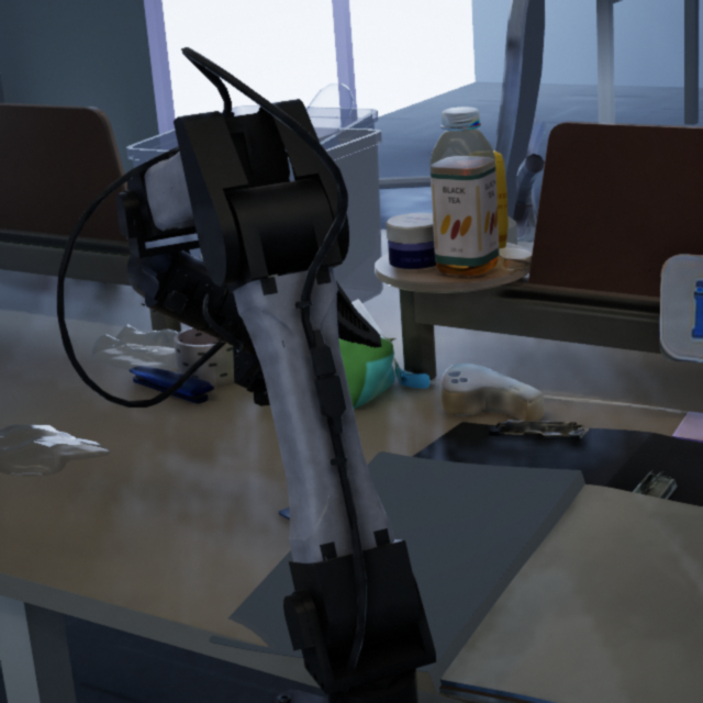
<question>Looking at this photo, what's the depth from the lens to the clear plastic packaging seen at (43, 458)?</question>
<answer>158cm</answer>
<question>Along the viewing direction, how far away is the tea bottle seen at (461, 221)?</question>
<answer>160cm</answer>
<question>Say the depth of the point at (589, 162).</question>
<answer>156cm</answer>
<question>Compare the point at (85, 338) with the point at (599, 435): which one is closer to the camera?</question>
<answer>The point at (599, 435)</answer>
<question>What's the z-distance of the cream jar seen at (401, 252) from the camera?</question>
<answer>167cm</answer>
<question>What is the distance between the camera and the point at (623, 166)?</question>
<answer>154cm</answer>
